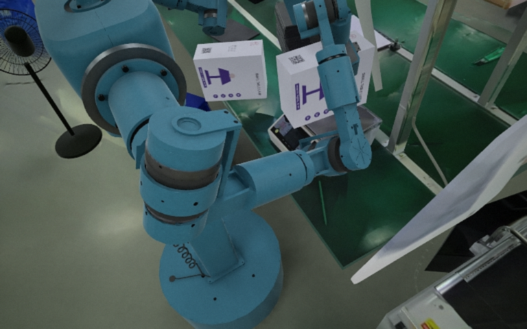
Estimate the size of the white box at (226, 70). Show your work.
True size ≈ 27.9 cm
Opposite edges: (197, 73), (265, 68)
Apparent size = sqrt((265 - 197)^2 + (73 - 68)^2) = 68 px
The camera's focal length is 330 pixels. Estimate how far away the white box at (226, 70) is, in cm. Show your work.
Distance from the camera = focal length * true size / apparent size = 330 * 27.9 / 68 = 135.4 cm
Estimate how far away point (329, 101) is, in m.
0.66
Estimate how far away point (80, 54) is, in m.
0.51
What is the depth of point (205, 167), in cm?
39.2
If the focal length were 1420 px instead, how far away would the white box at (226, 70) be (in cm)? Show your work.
Distance from the camera = focal length * true size / apparent size = 1420 * 27.9 / 68 = 582.6 cm
